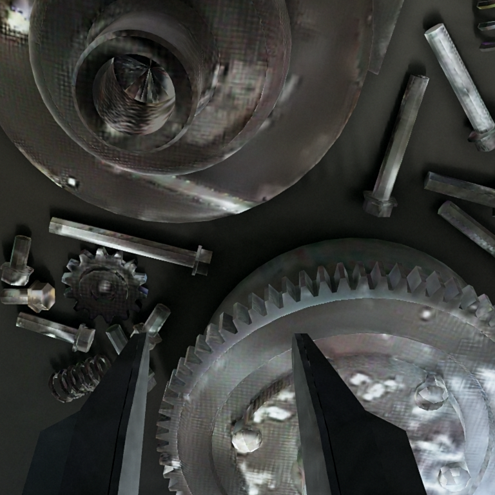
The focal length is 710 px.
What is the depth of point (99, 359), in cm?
25.0
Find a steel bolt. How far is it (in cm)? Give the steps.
Position in the image: (404, 125)
Opposite edges: (375, 215), (411, 73)
Size in the image = sqrt((411 - 375)^2 + (215 - 73)^2) = 146 px
Real size ≈ 4.0 cm
Depth = focal length * real size / size in the image = 710 * 4.0 / 146 = 19.5 cm
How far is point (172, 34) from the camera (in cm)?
14.5
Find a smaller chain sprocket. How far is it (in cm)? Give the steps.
Position in the image: (116, 288)
Opposite edges: (62, 276), (147, 293)
Size in the image = sqrt((147 - 62)^2 + (293 - 276)^2) = 87 px
Real size ≈ 2.8 cm
Depth = focal length * real size / size in the image = 710 * 2.8 / 87 = 22.9 cm
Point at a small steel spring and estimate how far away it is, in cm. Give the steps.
Position in the image: (82, 383)
Opposite edges: (75, 366), (87, 393)
Size in the image = sqrt((87 - 75)^2 + (393 - 366)^2) = 30 px
Real size ≈ 1.1 cm
Depth = focal length * real size / size in the image = 710 * 1.1 / 30 = 26.0 cm
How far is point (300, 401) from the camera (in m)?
0.124
